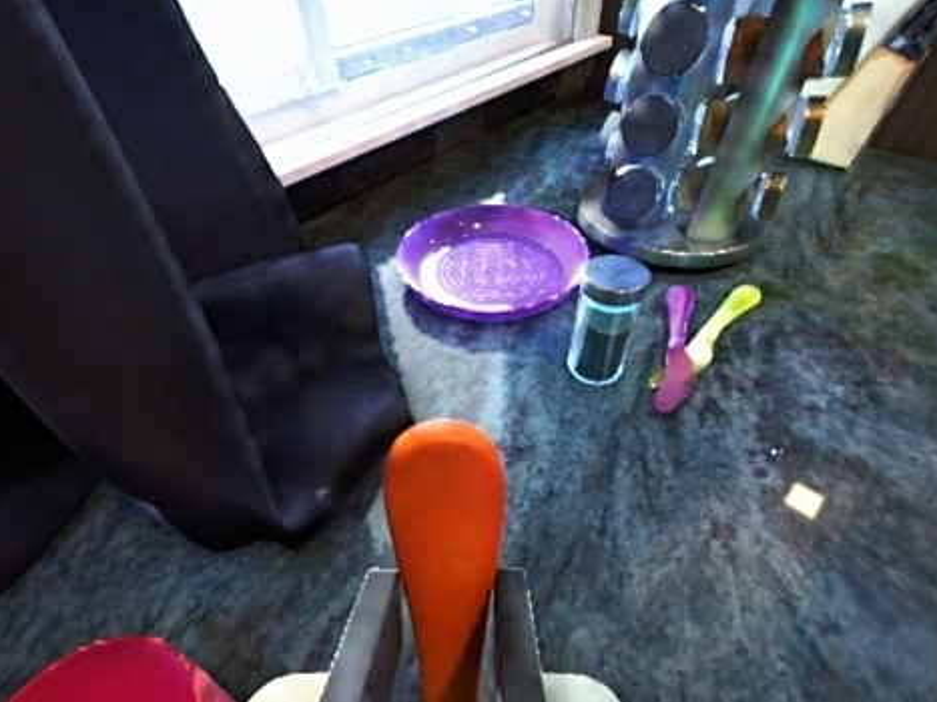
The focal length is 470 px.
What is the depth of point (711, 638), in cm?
25.0
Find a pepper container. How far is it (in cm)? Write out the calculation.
Position in the image: (596, 358)
Opposite edges: (572, 334), (629, 346)
Span in pixels = sqrt((629 - 572)**2 + (346 - 334)**2) = 58 px
Real span ~ 4.2 cm
Depth = focal length * real span / span in pixels = 470 * 4.2 / 58 = 34.0 cm
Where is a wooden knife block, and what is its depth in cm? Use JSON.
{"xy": [857, 127], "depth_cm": 56.8}
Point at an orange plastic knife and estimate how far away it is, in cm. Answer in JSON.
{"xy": [432, 548], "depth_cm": 9.3}
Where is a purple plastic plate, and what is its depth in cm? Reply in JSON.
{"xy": [516, 281], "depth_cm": 46.0}
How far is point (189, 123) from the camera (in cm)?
34.1
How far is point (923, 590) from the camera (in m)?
0.264
